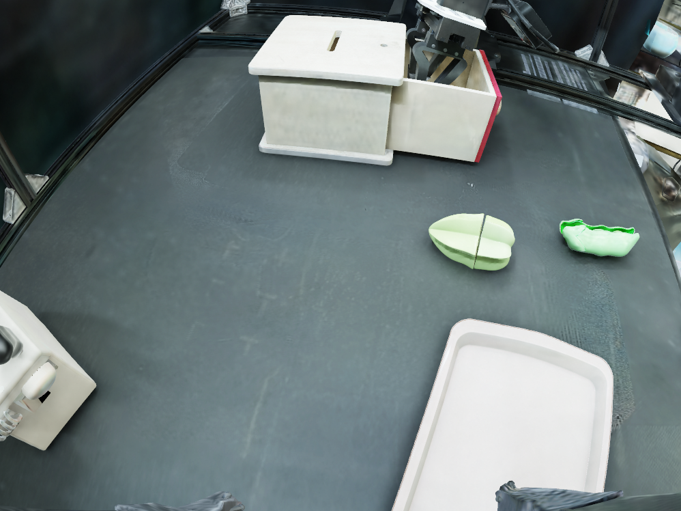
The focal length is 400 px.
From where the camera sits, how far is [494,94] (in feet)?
1.181

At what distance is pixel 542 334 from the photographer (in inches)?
11.71

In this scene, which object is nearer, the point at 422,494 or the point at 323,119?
the point at 422,494

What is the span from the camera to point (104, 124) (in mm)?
461

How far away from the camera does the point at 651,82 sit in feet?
1.939

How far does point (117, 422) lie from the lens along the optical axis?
0.259 meters

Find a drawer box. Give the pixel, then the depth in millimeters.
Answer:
[329,60], 358 millimeters

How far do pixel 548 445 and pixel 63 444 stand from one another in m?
0.370

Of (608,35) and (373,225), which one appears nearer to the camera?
(373,225)

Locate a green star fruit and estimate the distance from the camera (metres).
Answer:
(491,257), 0.321 metres

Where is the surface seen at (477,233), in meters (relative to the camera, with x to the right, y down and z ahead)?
(0.115, -0.017, 0.328)

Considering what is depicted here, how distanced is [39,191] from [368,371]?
41.2 centimetres

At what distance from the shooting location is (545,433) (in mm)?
257

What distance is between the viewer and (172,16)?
56.2 cm

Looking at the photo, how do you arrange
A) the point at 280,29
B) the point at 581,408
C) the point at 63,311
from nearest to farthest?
1. the point at 581,408
2. the point at 63,311
3. the point at 280,29

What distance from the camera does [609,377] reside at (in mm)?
270

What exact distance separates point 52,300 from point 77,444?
0.144 m

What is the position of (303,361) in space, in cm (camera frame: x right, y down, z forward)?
(-2.8, 8.0, 29.8)

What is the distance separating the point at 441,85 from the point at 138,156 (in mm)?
356
